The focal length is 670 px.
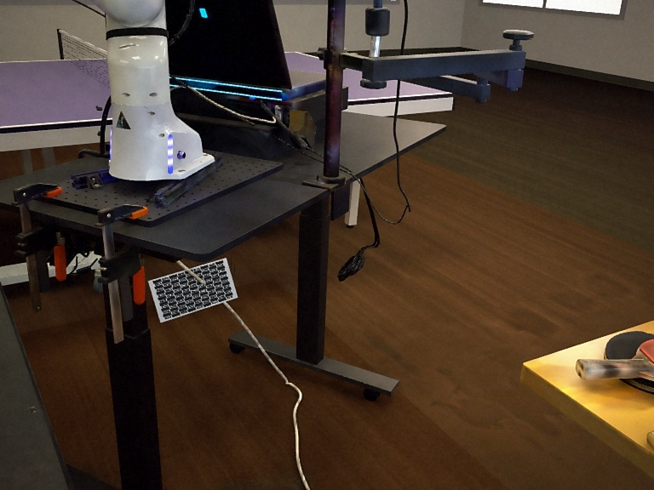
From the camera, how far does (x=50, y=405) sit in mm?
2020

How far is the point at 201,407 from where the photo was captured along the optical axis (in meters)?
2.035

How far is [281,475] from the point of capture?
178.0 centimetres

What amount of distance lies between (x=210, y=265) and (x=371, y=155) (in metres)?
0.556

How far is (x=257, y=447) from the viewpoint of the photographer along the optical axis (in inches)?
73.95

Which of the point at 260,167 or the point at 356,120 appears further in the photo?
the point at 356,120

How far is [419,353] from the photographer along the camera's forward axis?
2.364m

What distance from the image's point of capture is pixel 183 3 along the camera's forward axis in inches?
59.10

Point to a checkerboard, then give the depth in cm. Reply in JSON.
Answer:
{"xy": [176, 301], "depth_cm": 181.9}

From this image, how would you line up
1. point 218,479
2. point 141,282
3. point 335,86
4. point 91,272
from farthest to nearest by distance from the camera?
point 91,272
point 218,479
point 335,86
point 141,282

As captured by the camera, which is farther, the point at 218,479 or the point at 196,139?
the point at 218,479

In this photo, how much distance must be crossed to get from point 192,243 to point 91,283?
72.34 inches

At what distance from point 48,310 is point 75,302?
105mm

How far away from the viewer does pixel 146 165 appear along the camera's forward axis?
1.260 m

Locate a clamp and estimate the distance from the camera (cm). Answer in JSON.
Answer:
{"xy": [121, 270], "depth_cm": 116.5}

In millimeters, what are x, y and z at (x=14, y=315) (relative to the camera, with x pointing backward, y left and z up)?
(-2510, 1175, -265)

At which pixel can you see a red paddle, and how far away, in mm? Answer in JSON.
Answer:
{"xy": [620, 367], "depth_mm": 874}

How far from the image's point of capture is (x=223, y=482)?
1749mm

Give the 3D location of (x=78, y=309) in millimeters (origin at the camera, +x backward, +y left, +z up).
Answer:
(-2569, 957, -248)

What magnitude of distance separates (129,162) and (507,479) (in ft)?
4.216
